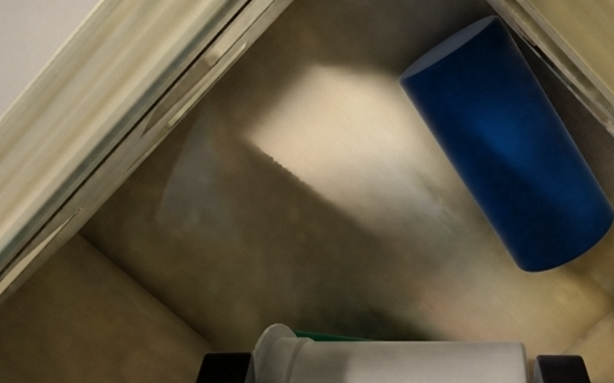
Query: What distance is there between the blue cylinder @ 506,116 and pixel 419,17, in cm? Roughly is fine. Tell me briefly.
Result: About 4 centimetres apart.
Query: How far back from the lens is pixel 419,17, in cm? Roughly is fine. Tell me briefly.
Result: It's roughly 21 centimetres from the lens.
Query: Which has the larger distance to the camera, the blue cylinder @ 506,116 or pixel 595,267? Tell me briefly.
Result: My answer is pixel 595,267.
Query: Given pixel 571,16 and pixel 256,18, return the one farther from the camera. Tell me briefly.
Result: The farther one is pixel 256,18.
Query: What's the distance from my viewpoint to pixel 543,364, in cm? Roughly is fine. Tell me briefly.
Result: Around 12 centimetres.
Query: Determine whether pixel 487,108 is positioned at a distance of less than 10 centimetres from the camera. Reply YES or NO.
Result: NO.
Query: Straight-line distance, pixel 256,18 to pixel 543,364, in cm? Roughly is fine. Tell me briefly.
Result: It's about 7 centimetres.
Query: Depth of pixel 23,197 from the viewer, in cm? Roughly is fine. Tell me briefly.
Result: Roughly 9 centimetres from the viewpoint.
